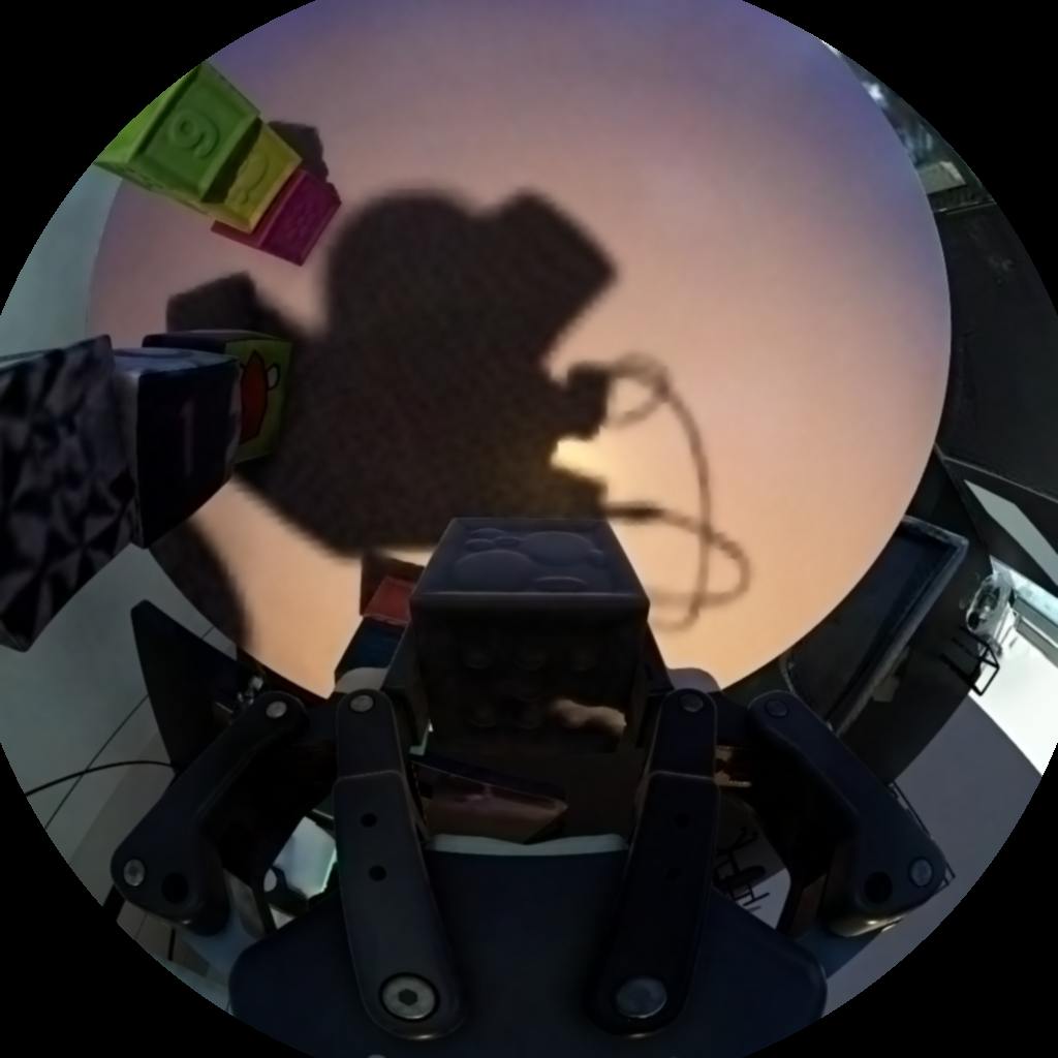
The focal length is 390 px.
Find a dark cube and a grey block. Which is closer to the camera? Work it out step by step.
Dark cube: at (180, 461), depth ≈ 12.3 cm
Grey block: at (535, 635), depth ≈ 8.8 cm
Compare the depths: 8.8 < 12.3
Closer to the camera: grey block
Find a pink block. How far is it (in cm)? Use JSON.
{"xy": [316, 203], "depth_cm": 16.1}
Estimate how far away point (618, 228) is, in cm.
19.6
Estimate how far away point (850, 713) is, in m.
0.490
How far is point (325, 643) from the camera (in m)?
0.300
